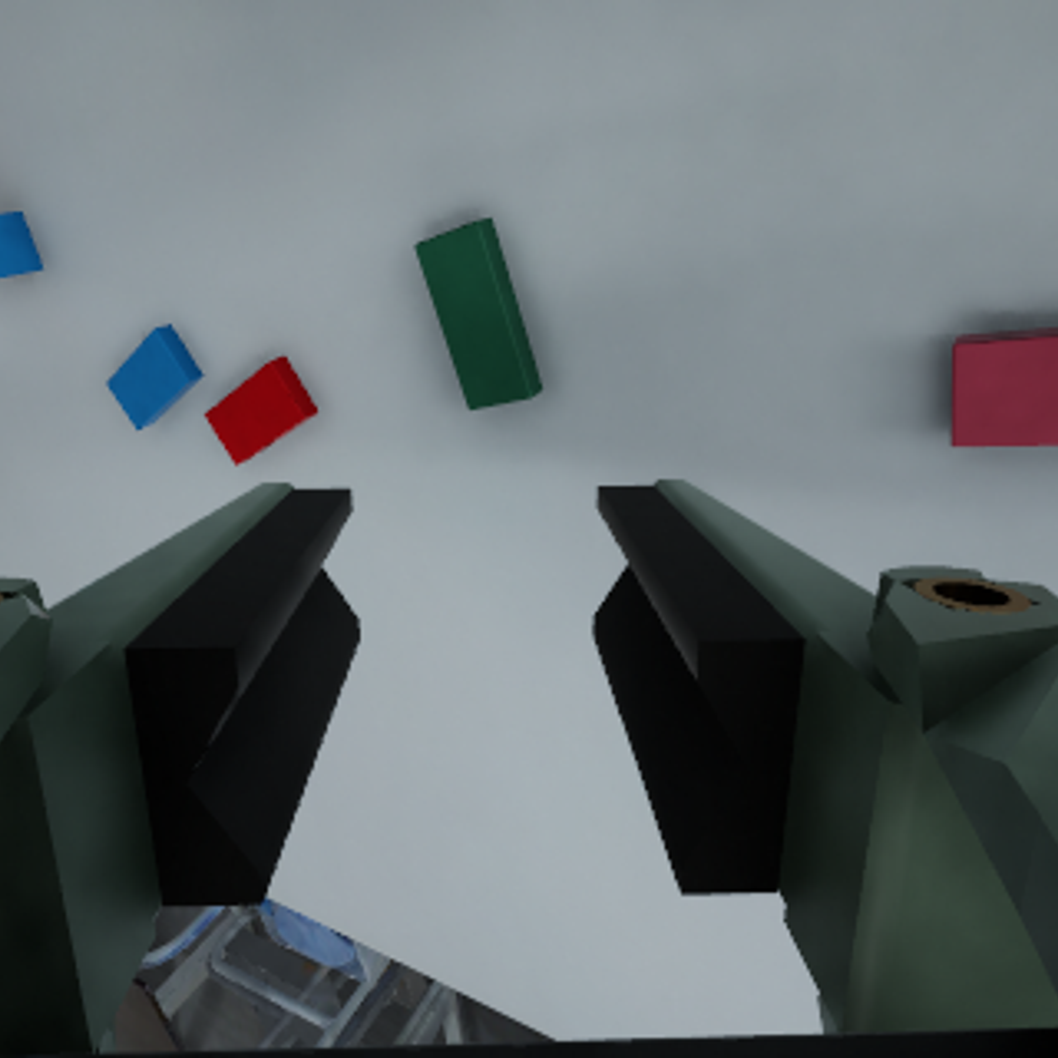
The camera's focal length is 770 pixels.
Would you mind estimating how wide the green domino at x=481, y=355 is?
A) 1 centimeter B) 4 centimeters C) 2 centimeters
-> C
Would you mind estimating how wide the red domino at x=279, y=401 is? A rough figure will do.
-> 2 centimeters
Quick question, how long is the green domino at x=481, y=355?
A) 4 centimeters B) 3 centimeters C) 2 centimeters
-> A
